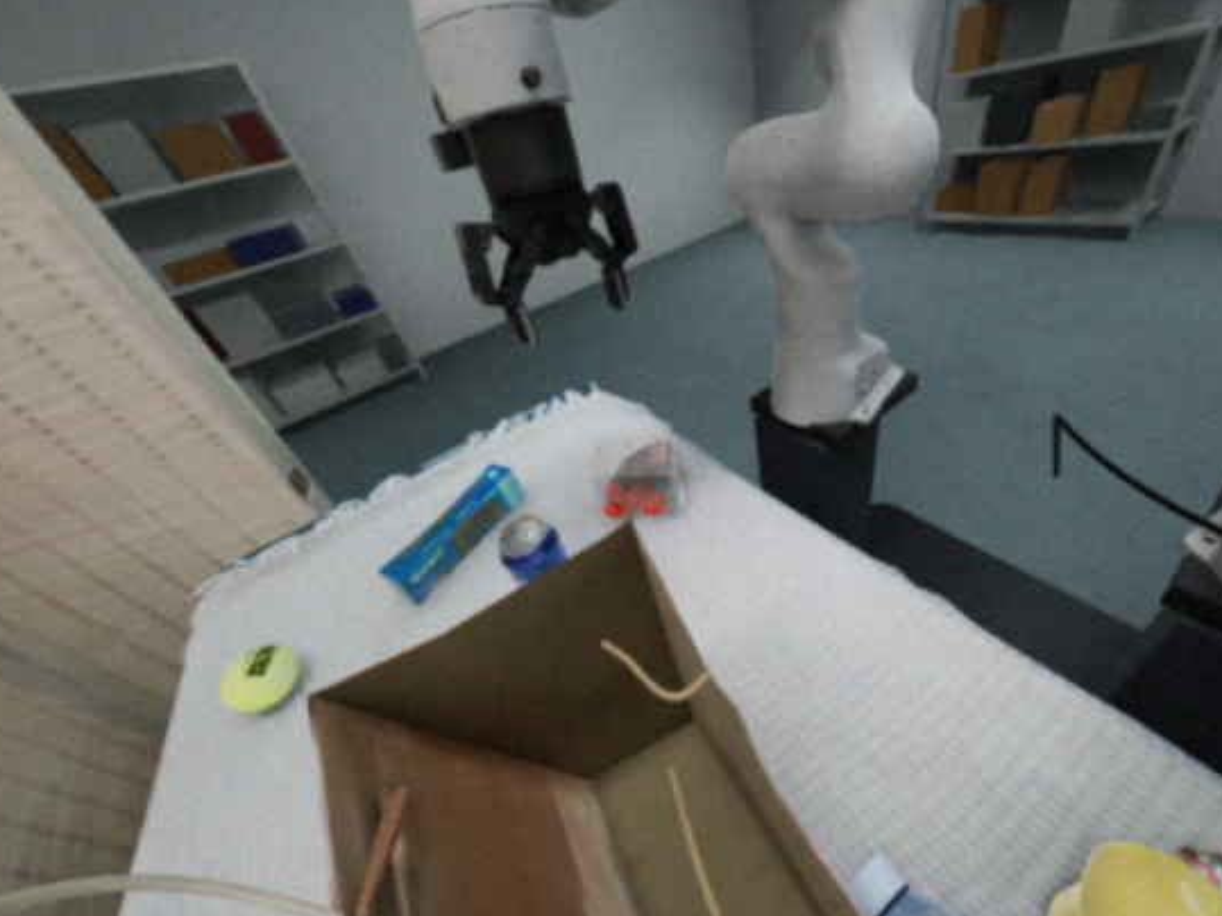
Input: What's the actual width of the clear plastic box @ 624,486? Tell me briefly.
Output: Roughly 13.5 cm.
Input: What's the distance from my viewpoint to the blue box @ 422,567? Tell me briefly.
Output: Close to 56.5 cm.
